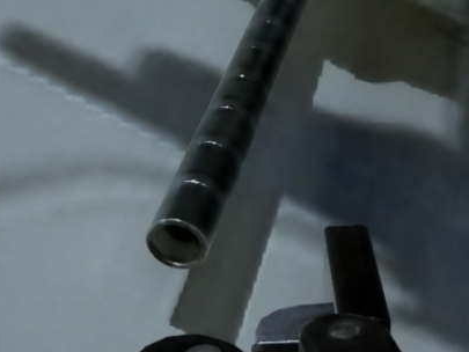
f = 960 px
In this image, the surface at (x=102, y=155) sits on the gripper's left.
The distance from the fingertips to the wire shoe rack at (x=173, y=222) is 16.8 centimetres.
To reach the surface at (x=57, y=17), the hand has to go left.
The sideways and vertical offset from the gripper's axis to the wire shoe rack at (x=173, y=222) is 6.9 centimetres to the left and 4.5 centimetres down.
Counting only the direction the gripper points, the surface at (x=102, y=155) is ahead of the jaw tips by 22.9 centimetres.
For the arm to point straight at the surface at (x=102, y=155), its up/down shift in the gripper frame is 4.7 centimetres down.
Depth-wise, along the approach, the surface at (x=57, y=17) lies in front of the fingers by 29.7 centimetres.
